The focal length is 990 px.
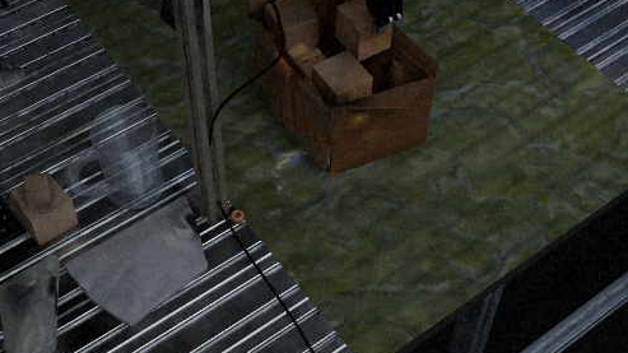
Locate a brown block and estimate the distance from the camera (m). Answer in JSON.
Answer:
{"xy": [38, 205], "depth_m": 1.304}

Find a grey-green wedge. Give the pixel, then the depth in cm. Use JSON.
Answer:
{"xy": [28, 339], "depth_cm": 122.5}

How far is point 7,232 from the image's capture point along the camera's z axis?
1334mm

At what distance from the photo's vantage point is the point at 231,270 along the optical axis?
1.32 metres

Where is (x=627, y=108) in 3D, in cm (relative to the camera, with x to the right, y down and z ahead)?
(47.7, -10.3, 150.2)

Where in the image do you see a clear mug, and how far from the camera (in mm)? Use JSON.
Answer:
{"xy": [128, 135], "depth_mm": 1368}

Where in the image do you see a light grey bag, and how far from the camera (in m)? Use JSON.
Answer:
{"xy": [121, 287], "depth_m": 1.286}

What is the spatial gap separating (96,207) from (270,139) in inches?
10.48

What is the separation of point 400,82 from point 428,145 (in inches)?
4.37

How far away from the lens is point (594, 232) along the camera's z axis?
7.448 ft

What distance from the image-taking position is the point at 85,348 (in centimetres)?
125.3

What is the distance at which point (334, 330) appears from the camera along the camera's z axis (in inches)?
49.91

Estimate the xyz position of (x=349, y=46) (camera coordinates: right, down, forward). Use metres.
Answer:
(0.048, -0.176, 1.347)

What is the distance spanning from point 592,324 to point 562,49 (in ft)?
2.03

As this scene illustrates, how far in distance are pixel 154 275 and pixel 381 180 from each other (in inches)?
13.64

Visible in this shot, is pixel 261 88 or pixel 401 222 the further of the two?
pixel 261 88

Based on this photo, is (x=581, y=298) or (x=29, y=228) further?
(x=581, y=298)

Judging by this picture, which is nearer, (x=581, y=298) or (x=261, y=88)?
(x=261, y=88)

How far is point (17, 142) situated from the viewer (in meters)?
1.45

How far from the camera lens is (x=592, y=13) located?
1.63 meters

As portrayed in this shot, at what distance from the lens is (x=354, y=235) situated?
1.36 metres
